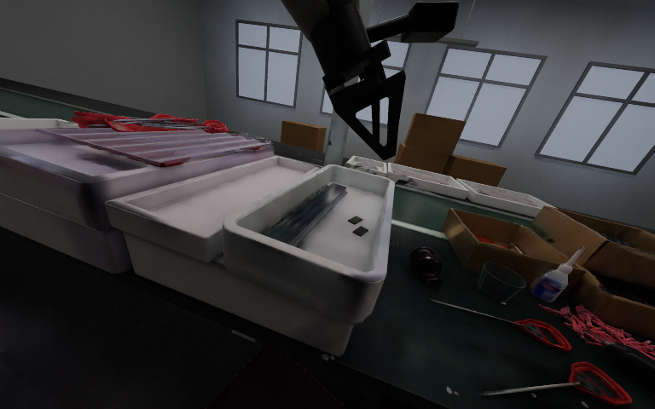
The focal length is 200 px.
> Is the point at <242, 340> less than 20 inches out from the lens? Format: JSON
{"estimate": false}
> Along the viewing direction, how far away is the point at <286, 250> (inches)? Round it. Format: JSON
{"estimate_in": 7}
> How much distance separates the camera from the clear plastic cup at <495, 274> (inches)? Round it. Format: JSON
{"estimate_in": 16}
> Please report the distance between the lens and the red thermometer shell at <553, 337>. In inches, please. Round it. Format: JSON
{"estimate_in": 12}
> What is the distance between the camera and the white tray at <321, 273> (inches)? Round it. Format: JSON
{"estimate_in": 7}
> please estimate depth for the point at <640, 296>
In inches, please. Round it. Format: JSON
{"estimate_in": 18}
